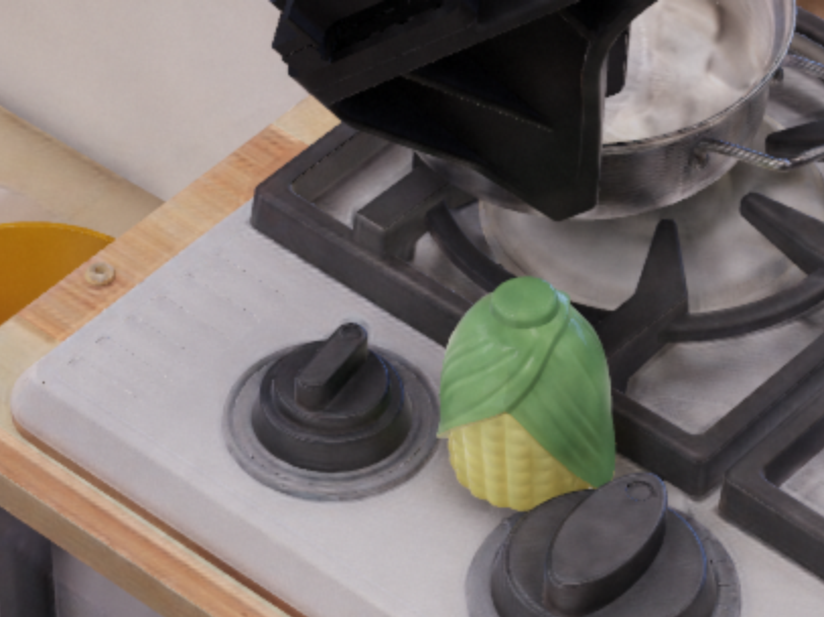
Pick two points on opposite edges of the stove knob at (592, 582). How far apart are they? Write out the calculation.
True size ≈ 4.7 cm
Opposite edges: (499, 614), (703, 546)
Apparent size = sqrt((703 - 499)^2 + (614 - 546)^2) = 215 px
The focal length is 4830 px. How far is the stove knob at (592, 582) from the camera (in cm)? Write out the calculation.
Distance from the camera = focal length * true size / apparent size = 4830 * 4.7 / 215 = 105.6 cm
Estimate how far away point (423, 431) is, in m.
1.079
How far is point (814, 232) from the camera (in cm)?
109.3
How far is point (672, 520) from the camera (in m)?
1.046
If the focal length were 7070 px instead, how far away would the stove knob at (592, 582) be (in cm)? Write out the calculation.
Distance from the camera = focal length * true size / apparent size = 7070 * 4.7 / 215 = 154.6 cm
